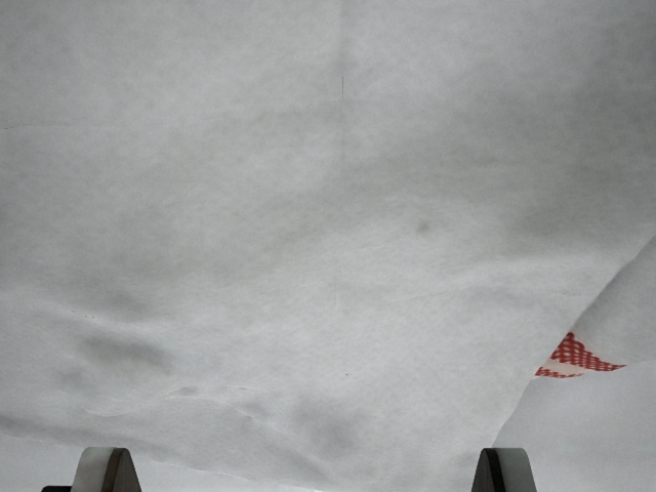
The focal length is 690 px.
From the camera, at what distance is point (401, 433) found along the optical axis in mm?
159

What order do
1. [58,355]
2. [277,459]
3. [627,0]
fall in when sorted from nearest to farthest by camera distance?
[627,0] → [58,355] → [277,459]

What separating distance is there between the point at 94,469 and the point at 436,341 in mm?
74

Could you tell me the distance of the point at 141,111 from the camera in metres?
0.09

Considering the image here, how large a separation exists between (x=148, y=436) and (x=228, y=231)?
91 millimetres

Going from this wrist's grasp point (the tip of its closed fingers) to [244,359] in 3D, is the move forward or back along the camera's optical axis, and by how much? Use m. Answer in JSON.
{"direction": "forward", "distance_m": 0.020}

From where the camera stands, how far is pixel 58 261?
0.11 metres

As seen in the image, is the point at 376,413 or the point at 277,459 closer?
the point at 376,413

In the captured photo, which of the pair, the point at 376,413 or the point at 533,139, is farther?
the point at 376,413

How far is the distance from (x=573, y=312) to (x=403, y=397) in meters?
0.04

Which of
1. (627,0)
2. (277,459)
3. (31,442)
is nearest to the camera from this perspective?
(627,0)

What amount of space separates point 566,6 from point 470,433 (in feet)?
0.37

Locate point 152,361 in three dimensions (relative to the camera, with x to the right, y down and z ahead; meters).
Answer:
(-0.037, 0.024, 0.145)

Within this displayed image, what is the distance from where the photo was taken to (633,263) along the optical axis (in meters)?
0.13

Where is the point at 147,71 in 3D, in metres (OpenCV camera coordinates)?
(-0.024, -0.023, 0.090)

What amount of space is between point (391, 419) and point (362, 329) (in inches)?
1.11

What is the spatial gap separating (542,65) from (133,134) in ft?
0.18

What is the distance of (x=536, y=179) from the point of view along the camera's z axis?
0.10 meters

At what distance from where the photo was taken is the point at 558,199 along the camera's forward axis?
10.6cm

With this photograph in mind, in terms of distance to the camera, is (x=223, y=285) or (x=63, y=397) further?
(x=63, y=397)

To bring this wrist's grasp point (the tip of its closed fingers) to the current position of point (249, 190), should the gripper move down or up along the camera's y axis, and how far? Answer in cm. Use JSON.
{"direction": "up", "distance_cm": 4.4}

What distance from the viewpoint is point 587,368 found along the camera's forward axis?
0.16 meters

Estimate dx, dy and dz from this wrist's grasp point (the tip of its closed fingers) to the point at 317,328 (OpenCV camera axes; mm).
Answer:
(2, -19, 17)

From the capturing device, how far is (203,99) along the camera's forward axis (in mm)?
93

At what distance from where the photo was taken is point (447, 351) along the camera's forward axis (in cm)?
15.0

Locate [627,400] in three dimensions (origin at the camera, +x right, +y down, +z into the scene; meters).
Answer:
(0.089, 0.046, 0.205)

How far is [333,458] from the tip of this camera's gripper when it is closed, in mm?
44
